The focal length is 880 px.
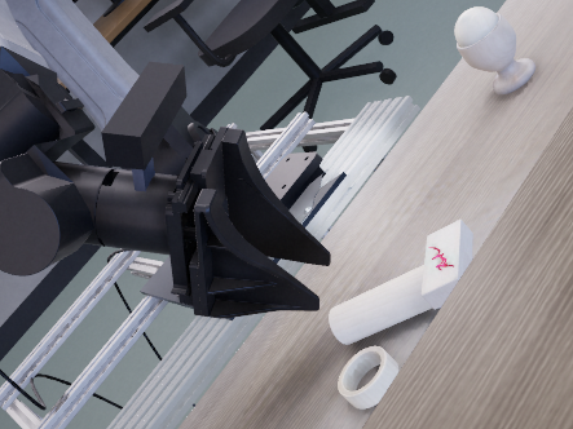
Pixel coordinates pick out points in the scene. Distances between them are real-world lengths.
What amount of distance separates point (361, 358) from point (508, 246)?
25.6 centimetres

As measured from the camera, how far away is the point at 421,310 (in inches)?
24.30

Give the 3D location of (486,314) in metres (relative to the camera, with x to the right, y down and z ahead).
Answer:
(0.082, 0.041, 0.360)

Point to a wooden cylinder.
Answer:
(399,306)

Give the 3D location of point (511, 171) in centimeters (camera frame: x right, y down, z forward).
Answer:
(17.5, -3.4, 68.1)

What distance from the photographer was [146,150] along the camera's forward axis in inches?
21.62

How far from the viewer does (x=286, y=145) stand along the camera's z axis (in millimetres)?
1098

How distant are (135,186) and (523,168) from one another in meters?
0.29

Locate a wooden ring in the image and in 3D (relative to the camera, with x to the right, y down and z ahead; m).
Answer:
(347, 375), at (0.042, 0.112, 0.616)

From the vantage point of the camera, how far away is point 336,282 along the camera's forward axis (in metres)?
0.75

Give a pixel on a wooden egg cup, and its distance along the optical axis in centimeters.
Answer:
(518, 71), 77.0 centimeters

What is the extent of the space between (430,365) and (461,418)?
38 millimetres

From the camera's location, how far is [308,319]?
73.6 centimetres

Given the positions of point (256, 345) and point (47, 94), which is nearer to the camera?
point (47, 94)

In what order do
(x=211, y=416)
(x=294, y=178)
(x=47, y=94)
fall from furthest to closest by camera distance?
(x=294, y=178) → (x=211, y=416) → (x=47, y=94)

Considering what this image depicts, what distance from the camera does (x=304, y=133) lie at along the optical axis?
1.10 meters

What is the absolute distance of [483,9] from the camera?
29.52 inches

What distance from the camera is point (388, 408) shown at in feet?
1.18

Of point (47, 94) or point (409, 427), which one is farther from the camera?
point (47, 94)

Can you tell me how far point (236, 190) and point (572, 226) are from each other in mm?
318

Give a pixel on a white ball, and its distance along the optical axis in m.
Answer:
(483, 21), 0.743 m
